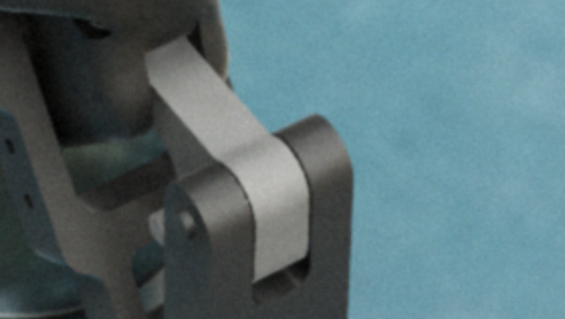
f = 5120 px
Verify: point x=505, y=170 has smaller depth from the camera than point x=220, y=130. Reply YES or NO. NO.
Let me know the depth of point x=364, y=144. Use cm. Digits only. 94.2
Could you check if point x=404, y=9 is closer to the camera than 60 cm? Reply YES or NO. NO.
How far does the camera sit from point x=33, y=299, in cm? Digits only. 79.9
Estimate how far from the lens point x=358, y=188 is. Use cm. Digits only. 93.7
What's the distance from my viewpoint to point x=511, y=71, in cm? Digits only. 95.4
